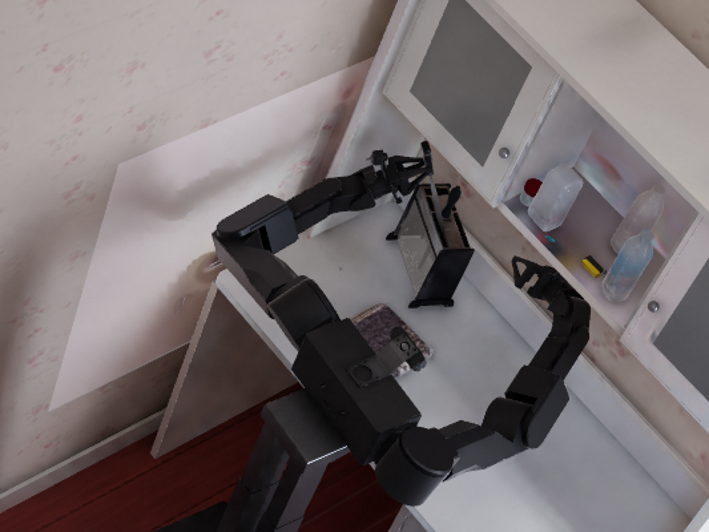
1. how far away is the translucent bottle at (628, 277) from the camera in this shot
about 4.11 metres
2. how far away is the spot at (133, 21) from the camera in this shot
about 3.69 metres
3. how far away is the spot at (283, 502) from the camera in this shot
about 4.01 metres
4. how far away is the spot at (450, 257) from the camera in this shot
about 4.59 metres
5. how far away is the spot at (526, 395) from the camera in this shot
about 4.14 metres
6. how far away is the spot at (173, 506) from the camera in this shot
about 5.08 metres
7. Quick one: depth of the spot at (294, 508)?
about 4.05 metres
